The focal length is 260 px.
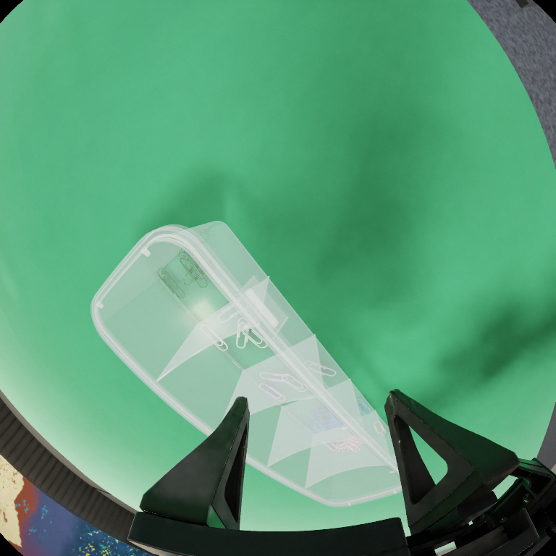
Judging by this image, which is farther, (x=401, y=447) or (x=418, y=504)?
(x=401, y=447)

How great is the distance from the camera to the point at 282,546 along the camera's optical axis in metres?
0.036

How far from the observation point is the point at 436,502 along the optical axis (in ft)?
0.191

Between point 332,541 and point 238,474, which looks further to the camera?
point 238,474

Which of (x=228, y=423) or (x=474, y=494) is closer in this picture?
(x=474, y=494)

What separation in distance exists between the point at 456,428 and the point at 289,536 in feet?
0.238

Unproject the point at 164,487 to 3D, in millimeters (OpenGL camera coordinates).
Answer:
(-31, -57, -50)

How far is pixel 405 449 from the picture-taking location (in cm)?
9.5

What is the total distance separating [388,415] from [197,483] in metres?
0.101

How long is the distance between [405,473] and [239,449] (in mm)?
79

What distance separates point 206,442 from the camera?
7.5 cm

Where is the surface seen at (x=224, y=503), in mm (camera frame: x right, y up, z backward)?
(-17, -70, -58)

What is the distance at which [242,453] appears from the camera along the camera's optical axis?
3.87 inches

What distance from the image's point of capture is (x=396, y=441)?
10.1cm

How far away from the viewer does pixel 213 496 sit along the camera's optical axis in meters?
0.050

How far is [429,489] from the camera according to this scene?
77 mm
